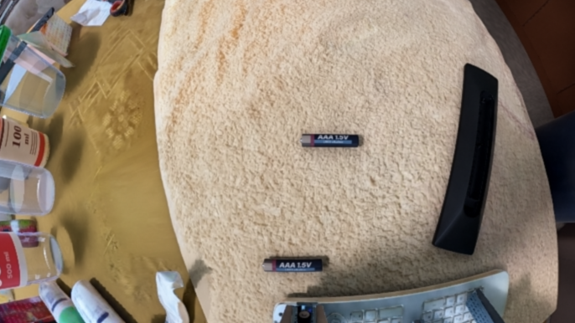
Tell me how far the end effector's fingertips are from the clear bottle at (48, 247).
Roughly 298 millimeters.

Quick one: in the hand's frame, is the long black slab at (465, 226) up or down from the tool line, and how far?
Up 59 millimeters.

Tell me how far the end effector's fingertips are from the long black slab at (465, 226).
Roughly 142 millimeters.

